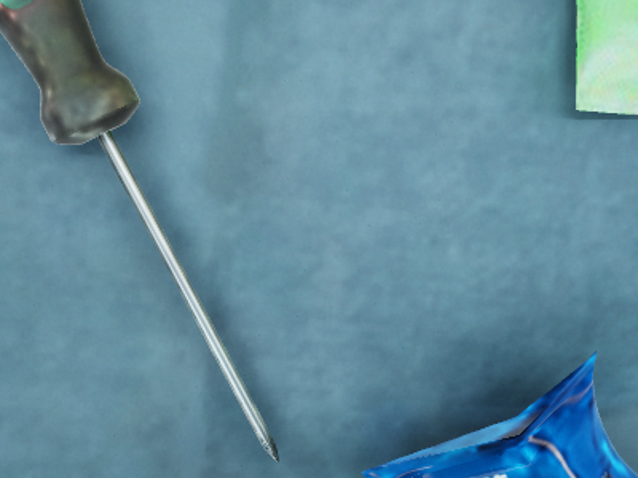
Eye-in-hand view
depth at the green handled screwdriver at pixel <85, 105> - 13.4 centimetres
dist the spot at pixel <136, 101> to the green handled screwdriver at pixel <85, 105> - 1.3 centimetres
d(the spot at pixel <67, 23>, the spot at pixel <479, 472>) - 14.6 centimetres
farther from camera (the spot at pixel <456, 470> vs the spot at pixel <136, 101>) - the spot at pixel <456, 470>
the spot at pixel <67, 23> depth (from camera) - 13.4 centimetres
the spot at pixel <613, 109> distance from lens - 17.0 centimetres
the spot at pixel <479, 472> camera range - 16.5 centimetres
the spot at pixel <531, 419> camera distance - 15.9 centimetres
